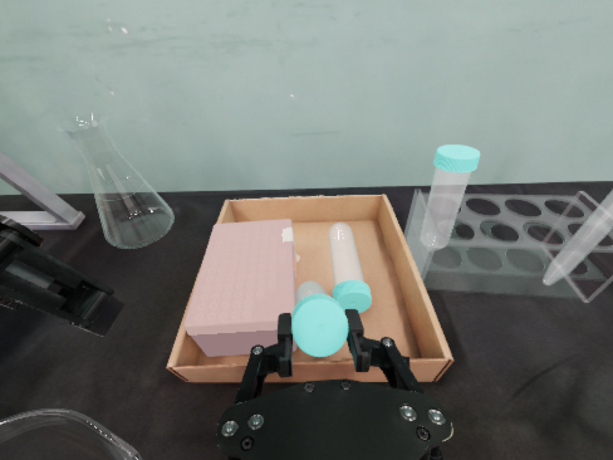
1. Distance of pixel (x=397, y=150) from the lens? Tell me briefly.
Estimated at 0.676 metres.
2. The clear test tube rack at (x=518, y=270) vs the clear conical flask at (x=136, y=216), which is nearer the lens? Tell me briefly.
Closer: the clear test tube rack
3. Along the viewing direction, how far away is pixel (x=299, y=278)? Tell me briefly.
0.297 metres, roughly.
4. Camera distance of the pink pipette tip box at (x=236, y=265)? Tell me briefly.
Estimated at 0.238 metres.
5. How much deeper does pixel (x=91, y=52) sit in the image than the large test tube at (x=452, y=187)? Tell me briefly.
Depth difference is 0.284 metres.
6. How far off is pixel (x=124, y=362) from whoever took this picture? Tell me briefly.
Roughly 0.236 metres from the viewpoint.
